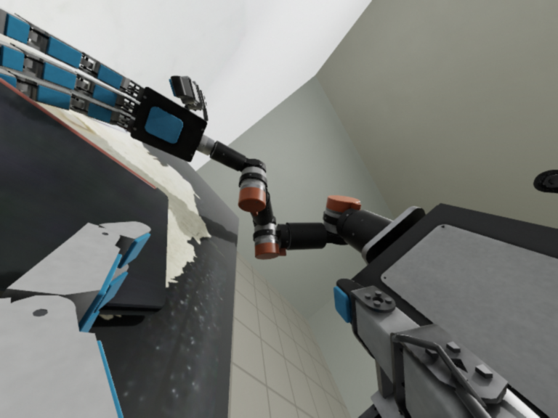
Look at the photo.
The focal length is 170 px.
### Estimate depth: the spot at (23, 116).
7.8 inches from the camera.

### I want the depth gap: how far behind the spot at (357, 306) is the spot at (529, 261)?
My estimate is 4.8 inches.

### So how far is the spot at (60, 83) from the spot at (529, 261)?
I'd say 28.4 inches.

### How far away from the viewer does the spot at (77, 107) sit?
11.4 inches or so.

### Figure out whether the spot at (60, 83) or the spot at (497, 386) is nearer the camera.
Closer: the spot at (497, 386)

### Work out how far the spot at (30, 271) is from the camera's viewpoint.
The spot at (30, 271) sits about 2.4 inches away.

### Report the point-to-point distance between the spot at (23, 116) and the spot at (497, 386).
Estimated: 16.9 inches.

